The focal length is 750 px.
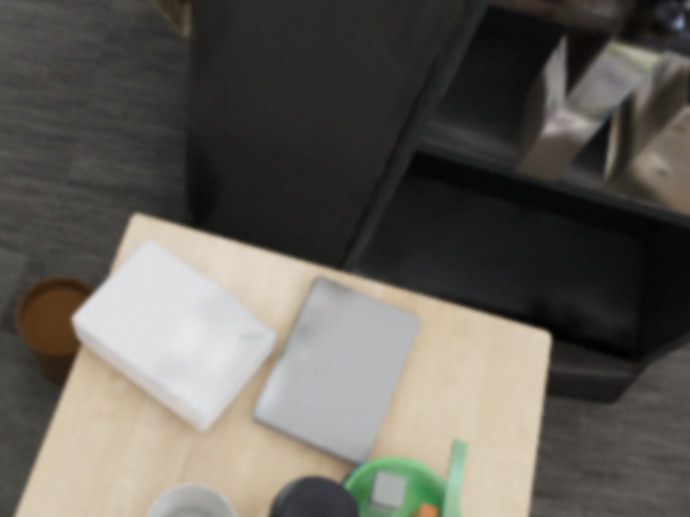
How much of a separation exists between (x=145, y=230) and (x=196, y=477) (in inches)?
13.67

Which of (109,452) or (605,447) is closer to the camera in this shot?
(109,452)

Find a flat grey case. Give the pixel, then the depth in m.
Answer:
[301, 398], 0.920 m

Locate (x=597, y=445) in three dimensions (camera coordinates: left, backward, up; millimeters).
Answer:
(-659, -2092, -506)

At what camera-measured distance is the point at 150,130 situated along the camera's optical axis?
2.217 meters

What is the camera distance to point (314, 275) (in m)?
1.030

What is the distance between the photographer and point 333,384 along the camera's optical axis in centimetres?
93.8

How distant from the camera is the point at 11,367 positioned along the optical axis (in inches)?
71.84

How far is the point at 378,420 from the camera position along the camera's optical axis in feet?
3.047

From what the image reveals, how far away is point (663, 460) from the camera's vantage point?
6.931 feet

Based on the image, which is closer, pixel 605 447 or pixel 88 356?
pixel 88 356

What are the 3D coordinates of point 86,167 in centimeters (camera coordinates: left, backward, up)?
(75.4, -212.5, 26.9)

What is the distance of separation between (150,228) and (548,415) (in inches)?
56.47

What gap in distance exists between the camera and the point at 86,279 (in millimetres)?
1983

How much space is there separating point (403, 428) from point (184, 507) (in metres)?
0.295

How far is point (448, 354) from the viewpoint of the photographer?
1.019m

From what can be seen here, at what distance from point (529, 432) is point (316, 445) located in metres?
0.281
